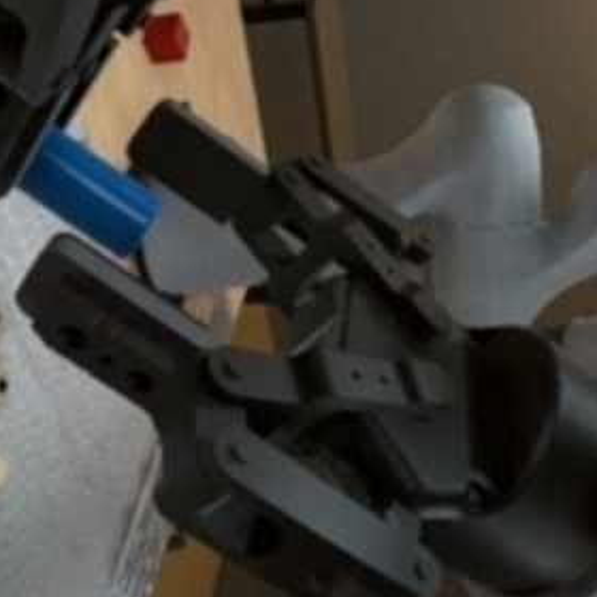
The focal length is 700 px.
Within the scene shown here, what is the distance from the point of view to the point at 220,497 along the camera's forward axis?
129 mm

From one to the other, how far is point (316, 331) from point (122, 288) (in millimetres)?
63

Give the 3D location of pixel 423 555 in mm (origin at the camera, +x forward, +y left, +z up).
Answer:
(141, -27, -55)

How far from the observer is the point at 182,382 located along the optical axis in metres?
0.135

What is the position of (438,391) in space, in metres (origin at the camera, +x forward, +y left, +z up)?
(0.168, -0.034, -0.023)

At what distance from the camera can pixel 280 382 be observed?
0.479 feet

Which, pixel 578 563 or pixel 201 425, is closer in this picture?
pixel 201 425

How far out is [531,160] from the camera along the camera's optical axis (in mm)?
617

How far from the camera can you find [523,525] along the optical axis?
16.9 cm

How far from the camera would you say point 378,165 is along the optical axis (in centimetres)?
65.4

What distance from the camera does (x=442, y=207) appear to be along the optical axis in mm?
635

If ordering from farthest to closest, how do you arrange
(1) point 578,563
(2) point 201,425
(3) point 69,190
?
(1) point 578,563
(3) point 69,190
(2) point 201,425

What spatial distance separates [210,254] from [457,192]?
0.799 ft

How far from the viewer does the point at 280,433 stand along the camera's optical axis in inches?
6.16

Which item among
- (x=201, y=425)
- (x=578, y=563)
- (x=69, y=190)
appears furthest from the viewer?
(x=578, y=563)

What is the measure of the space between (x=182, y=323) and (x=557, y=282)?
56.5 centimetres

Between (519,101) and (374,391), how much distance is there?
53.4 centimetres

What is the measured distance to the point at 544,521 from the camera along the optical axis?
16.9cm

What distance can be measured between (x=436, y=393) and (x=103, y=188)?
0.305 ft

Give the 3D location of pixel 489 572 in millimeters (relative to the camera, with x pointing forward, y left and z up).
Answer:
(182, -54, -77)
